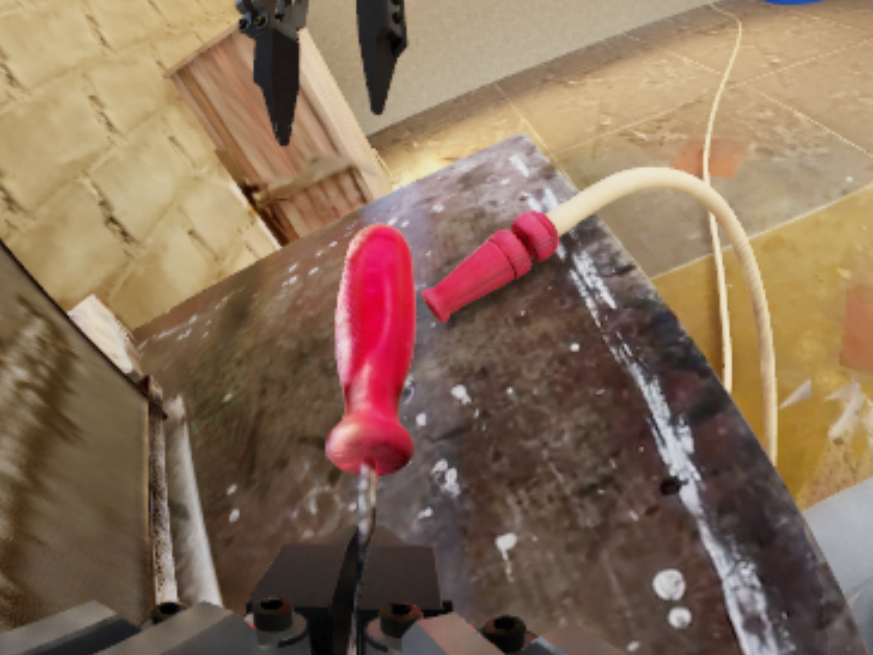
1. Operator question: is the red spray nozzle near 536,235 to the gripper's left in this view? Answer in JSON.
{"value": false}
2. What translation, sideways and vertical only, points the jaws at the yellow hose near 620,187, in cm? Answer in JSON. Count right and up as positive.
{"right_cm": 16.1, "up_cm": 15.3}
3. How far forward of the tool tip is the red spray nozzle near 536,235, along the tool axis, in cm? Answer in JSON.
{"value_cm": 19.5}
